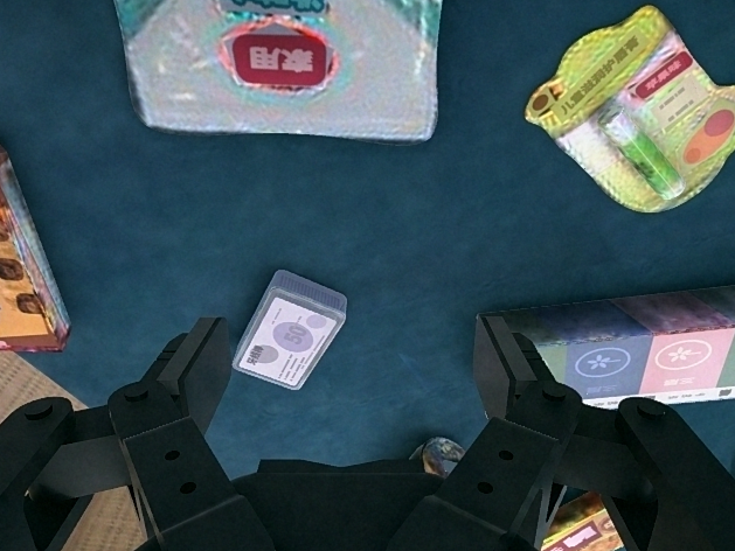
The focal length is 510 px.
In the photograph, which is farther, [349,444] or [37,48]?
[349,444]

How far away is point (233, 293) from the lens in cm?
38.1

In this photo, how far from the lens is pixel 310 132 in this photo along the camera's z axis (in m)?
0.299

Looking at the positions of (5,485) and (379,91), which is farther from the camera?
(379,91)

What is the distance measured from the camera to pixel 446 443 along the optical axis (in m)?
0.474

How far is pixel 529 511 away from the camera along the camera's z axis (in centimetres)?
9.4

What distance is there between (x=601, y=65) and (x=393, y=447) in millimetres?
365

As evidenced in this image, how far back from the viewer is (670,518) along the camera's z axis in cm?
8.8

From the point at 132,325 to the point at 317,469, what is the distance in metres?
0.354

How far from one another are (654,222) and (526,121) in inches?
4.68

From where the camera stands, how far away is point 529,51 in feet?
0.917

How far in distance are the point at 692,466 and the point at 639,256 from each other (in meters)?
0.299

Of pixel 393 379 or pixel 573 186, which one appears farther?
pixel 393 379

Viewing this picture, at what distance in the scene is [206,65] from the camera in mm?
275

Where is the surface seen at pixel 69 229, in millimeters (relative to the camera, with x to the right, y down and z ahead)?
(-205, -32, 351)

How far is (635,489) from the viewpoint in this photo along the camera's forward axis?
108 millimetres

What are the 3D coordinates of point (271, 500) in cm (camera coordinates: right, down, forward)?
(-1.6, 3.8, 8.6)
